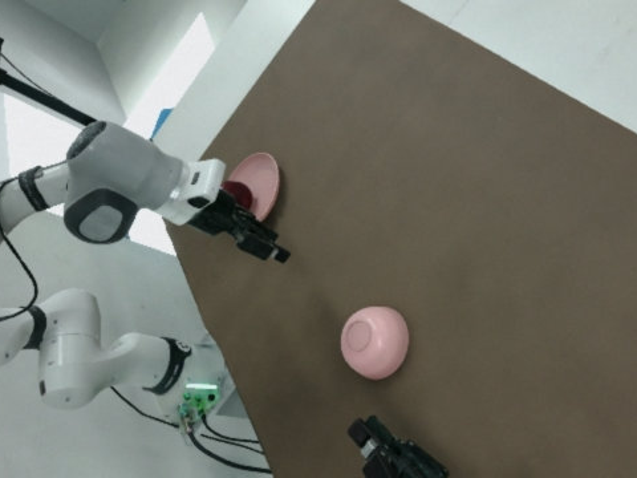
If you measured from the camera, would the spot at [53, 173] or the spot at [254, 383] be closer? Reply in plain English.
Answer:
Pretty sure it's the spot at [53, 173].
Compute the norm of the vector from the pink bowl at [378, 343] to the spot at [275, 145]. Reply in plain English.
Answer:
Looks like 62.2cm.
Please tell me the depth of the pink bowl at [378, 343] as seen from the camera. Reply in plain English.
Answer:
About 84.9cm.
